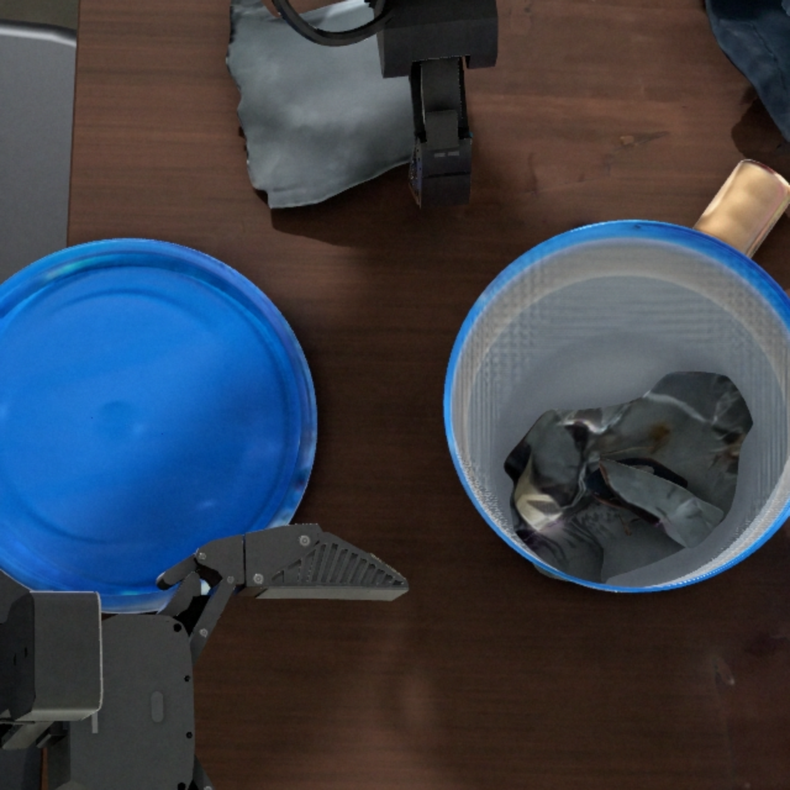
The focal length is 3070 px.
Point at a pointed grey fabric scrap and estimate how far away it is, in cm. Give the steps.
Pixel: (654, 498)
Opposite edges: (600, 468), (711, 533)
Span in pixels = √((711 - 600)² + (533 - 468)²) = 129 px
Actual span ≈ 6.3 cm
Distance from the camera = focal length × actual span / span in pixels = 3070 × 6.3 / 129 = 149.9 cm
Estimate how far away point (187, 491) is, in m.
1.539
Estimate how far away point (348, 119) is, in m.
1.573
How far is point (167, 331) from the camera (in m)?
1.559
